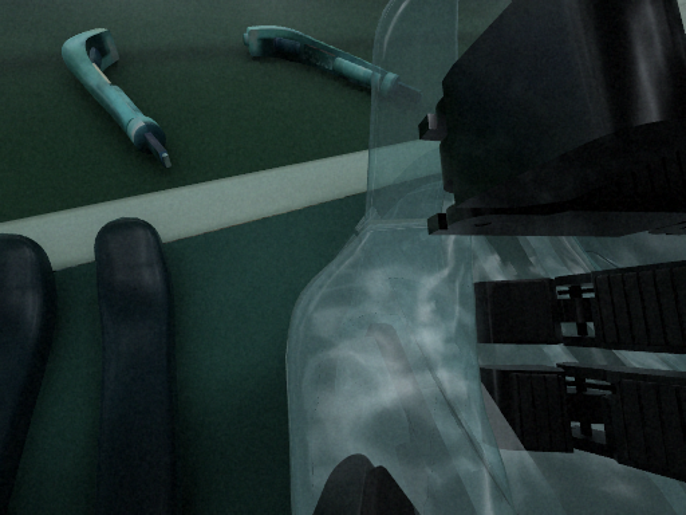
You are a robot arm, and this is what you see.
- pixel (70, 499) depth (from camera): 101 mm
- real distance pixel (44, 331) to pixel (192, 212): 82 mm
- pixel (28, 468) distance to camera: 104 mm
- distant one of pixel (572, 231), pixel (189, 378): Pixel (189, 378)
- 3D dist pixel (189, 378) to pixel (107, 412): 26 mm
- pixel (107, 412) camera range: 107 mm
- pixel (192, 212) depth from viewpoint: 180 mm
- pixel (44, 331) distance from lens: 123 mm
